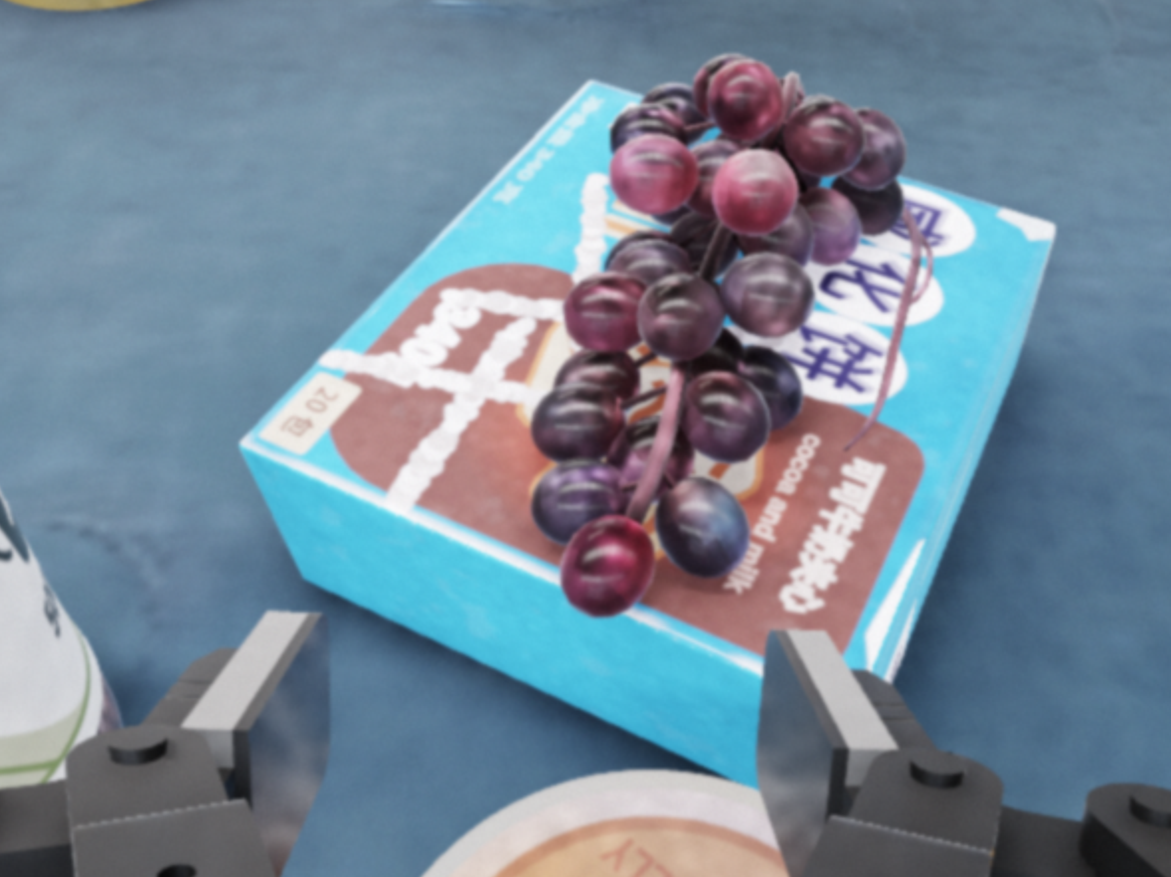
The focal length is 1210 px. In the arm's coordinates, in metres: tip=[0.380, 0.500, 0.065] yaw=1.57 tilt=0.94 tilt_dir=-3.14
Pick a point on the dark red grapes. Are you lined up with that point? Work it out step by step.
Dark red grapes: pixel (623, 305)
Going straight down, the gripper lands at: (543, 863)
Offset right in the image ~ 0.013 m
Offset up in the image ~ 0.109 m
Image right, in the arm's axes = (cos(yaw), sin(yaw)) = (cos(1.57), sin(1.57)) = (0.001, 1.000)
Image up, in the arm's axes = (-sin(yaw), cos(yaw)) = (-1.000, 0.001)
Move = offset right * image right + offset up * image up = 0.013 * (0.001, 1.000) + 0.109 * (-1.000, 0.001) = (-0.109, 0.013) m
Target = tip + move = (0.380, 0.500) + (-0.109, 0.013) = (0.271, 0.513) m
Length of the move = sqrt((-0.109)**2 + 0.013**2) = 0.110 m
Lined up (within 0.02 m)? 0.110 >= 0.02, so no
